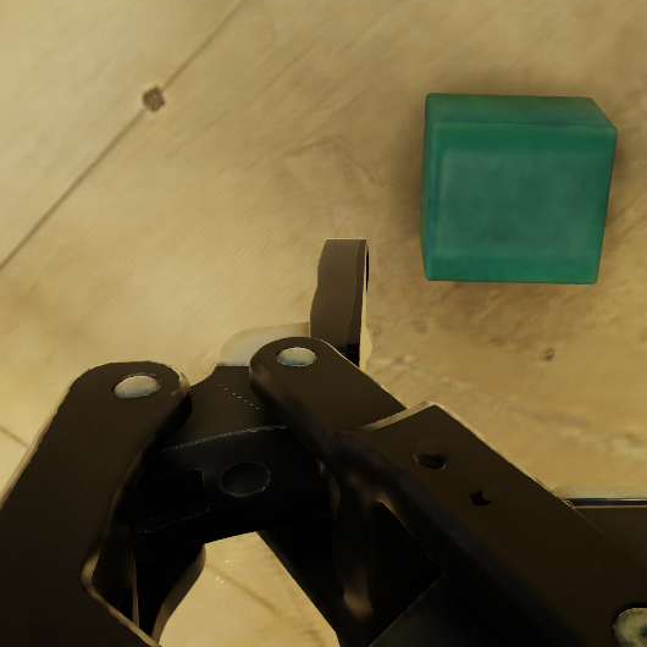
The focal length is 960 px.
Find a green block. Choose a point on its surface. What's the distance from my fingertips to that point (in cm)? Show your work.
Where the fingertips would meet: at (562, 270), depth ≈ 16.9 cm
Green block: at (553, 171), depth ≈ 20.6 cm
Forward = object depth − fingertip depth = 20.6 − 16.9 = 3.7 cm
Right of the fingertips ≈ 0.5 cm
Down from the fingertips ≈ -2.2 cm
Total distance = √(forward² + right² + down²) = √(3.7² + 0.5² + (-2.2)²) = 4.3 cm
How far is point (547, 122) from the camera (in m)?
0.204
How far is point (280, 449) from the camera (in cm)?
11.4
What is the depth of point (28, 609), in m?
0.079
